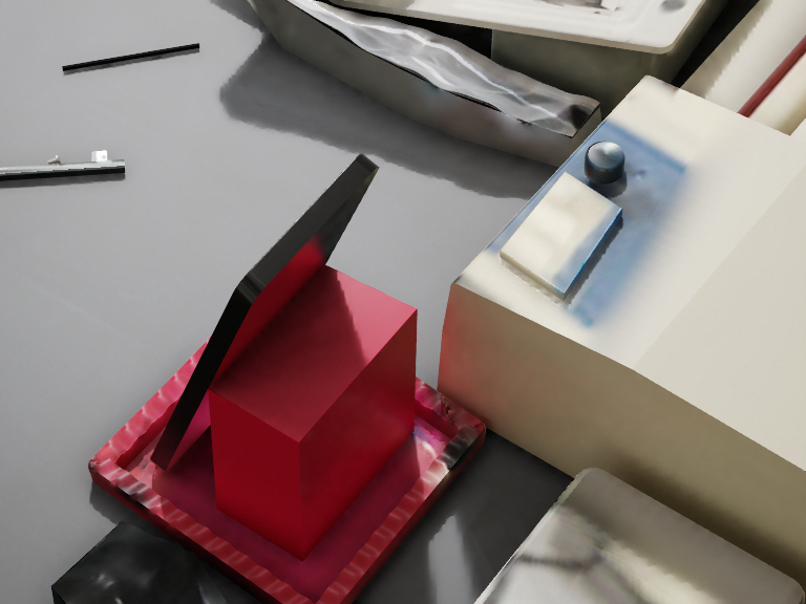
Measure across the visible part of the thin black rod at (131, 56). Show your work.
Physical span: about 6.2 cm
Opposite edges: (61, 68), (199, 45)
Span in the image = sqrt((199 - 61)^2 + (68 - 45)^2) = 140 px
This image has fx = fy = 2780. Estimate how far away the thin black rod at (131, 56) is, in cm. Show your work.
Distance = focal length * physical span / span in the image = 2780 * 6.2 / 140 = 123.1 cm
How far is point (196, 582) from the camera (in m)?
1.043
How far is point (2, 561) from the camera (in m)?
1.087
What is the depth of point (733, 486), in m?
1.044
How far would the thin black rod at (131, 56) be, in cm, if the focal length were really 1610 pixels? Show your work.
Distance = focal length * physical span / span in the image = 1610 * 6.2 / 140 = 71.3 cm
